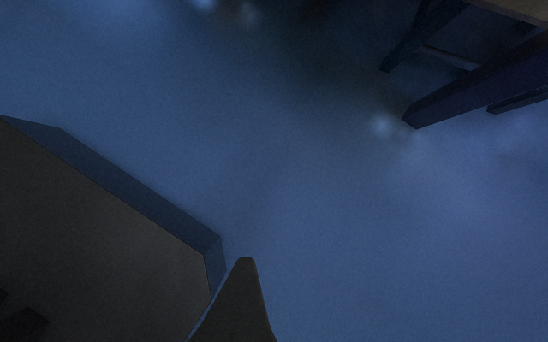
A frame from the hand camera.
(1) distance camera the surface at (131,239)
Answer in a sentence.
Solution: The distance between the lens and the surface at (131,239) is 26 inches.
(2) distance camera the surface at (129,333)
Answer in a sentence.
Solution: The distance between the lens and the surface at (129,333) is 25 inches.
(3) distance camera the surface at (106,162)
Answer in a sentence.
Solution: The distance between the lens and the surface at (106,162) is 33 inches.
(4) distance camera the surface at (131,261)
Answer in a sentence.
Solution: The distance between the lens and the surface at (131,261) is 26 inches.
